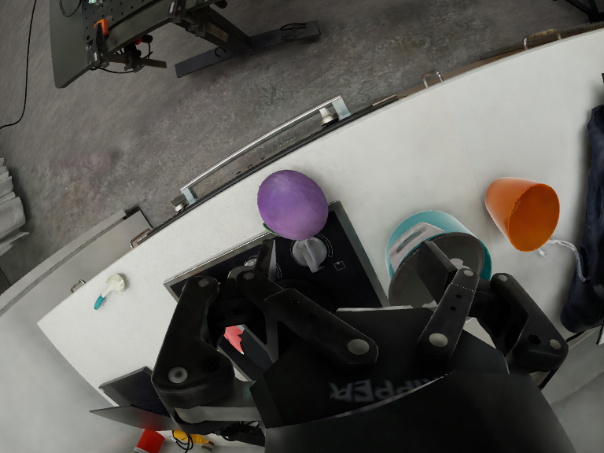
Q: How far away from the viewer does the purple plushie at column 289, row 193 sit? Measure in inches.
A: around 10.5 in
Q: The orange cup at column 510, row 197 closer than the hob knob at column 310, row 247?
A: yes
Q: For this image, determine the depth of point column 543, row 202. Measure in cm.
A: around 23.9 cm
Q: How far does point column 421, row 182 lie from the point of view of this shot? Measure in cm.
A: around 30.3 cm
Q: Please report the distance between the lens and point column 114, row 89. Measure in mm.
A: around 1117 mm
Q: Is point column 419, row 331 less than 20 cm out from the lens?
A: yes
